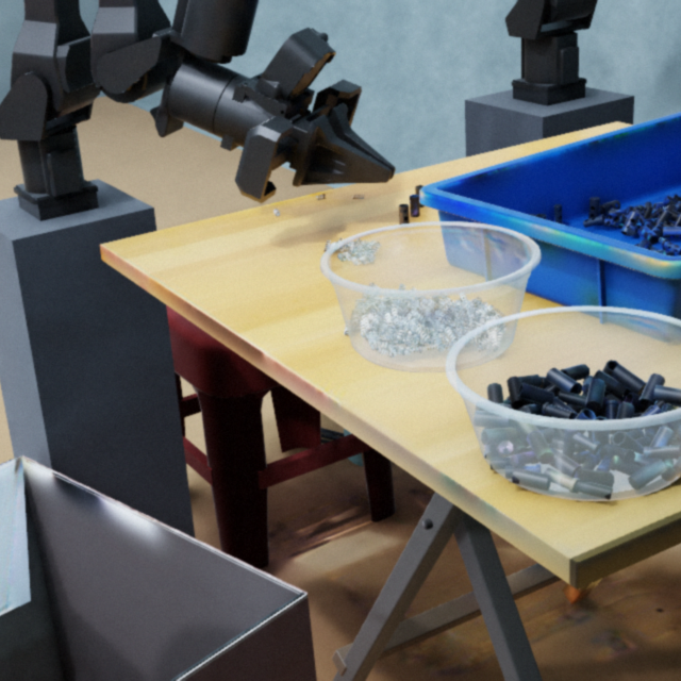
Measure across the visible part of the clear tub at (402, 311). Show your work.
Real size: about 11.4 cm
Opposite edges: (337, 296), (523, 296)
Size in pixels = 523 - 337 = 186 px
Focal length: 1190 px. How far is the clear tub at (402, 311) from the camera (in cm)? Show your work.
Depth = focal length * real size / size in pixels = 1190 * 11.4 / 186 = 72.9 cm
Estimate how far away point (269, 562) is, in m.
1.449
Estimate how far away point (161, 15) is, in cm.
104.9
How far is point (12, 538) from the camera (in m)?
1.149
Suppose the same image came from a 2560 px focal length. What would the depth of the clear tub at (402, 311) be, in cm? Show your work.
Depth = focal length * real size / size in pixels = 2560 * 11.4 / 186 = 156.9 cm
